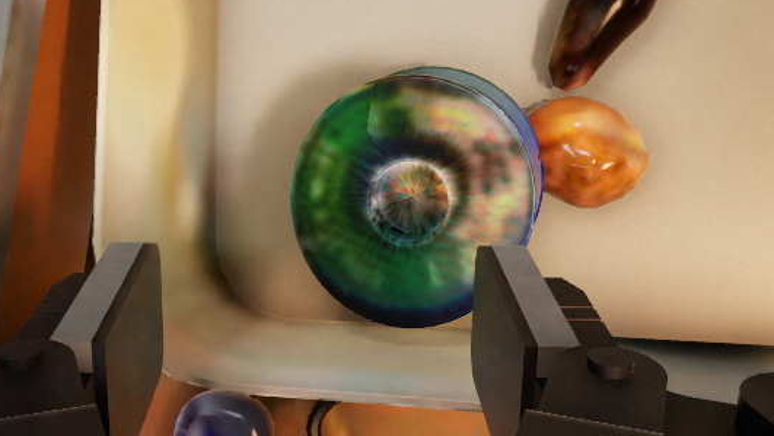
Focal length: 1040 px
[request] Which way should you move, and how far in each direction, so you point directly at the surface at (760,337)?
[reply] You point straight at the surface at (760,337) after moving 3.7 inches right and 1.3 inches down.
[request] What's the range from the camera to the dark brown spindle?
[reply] As far as I can tell, the dark brown spindle is 8.6 inches from the camera.
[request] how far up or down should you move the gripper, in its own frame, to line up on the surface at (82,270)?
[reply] The TCP, moving up or down in the gripper's own frame to center on the surface at (82,270), needs to go 1.2 inches down.
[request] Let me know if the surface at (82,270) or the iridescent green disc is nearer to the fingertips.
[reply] Of the surface at (82,270) and the iridescent green disc, the manipulator's fingertips sit nearer to the iridescent green disc.
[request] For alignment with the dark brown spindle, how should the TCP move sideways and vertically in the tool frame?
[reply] You point straight at the dark brown spindle after moving 2.2 inches right and 1.2 inches up.
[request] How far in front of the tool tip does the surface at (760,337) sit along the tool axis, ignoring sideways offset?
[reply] Measured along the approach axis, the fingertips are short of the surface at (760,337) by 2.5 inches.
